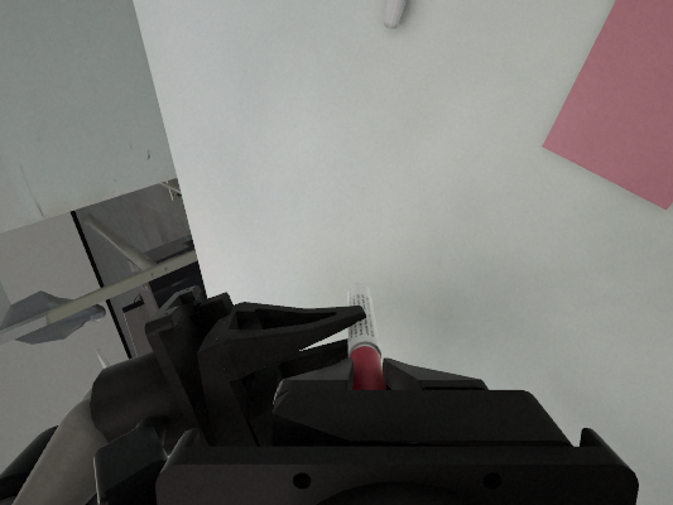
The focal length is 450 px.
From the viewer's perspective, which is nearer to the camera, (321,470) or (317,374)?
(321,470)

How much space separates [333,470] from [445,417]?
0.108ft

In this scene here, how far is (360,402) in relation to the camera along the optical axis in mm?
116

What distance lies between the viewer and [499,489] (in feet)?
0.307

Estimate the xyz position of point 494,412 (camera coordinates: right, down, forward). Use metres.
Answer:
(0.039, 0.040, 0.110)

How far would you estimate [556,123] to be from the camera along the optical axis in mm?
261

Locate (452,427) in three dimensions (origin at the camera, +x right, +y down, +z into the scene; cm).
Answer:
(2.8, 4.2, 10.6)

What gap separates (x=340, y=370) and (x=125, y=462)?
8.2 centimetres

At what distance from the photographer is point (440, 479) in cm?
9.3

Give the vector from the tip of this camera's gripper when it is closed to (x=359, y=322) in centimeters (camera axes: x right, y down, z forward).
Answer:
(-0.2, -1.5, 4.1)

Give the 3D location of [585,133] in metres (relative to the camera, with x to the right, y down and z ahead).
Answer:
(0.141, -0.068, 0.251)

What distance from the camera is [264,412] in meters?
0.222

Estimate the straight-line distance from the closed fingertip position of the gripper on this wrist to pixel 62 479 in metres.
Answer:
0.156

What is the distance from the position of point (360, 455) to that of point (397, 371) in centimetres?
6.4

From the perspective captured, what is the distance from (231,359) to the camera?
21.3 cm

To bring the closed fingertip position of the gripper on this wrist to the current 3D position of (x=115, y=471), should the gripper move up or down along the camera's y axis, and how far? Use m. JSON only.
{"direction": "down", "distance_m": 0.021}

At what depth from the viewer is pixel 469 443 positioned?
9.8 cm

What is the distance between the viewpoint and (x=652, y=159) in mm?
232

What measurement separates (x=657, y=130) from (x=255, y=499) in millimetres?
251

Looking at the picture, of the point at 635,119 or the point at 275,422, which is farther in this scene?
the point at 635,119

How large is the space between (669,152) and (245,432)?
257 mm

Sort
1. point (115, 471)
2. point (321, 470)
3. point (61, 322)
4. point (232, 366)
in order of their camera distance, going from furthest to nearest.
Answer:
point (61, 322) > point (232, 366) > point (115, 471) > point (321, 470)

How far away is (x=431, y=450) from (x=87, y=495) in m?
0.208

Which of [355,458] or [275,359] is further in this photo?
[275,359]

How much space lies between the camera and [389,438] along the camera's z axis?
0.345 feet

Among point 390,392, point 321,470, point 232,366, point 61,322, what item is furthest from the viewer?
point 61,322

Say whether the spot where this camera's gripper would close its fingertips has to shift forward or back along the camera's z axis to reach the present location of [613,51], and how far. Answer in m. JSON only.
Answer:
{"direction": "forward", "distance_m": 0.028}
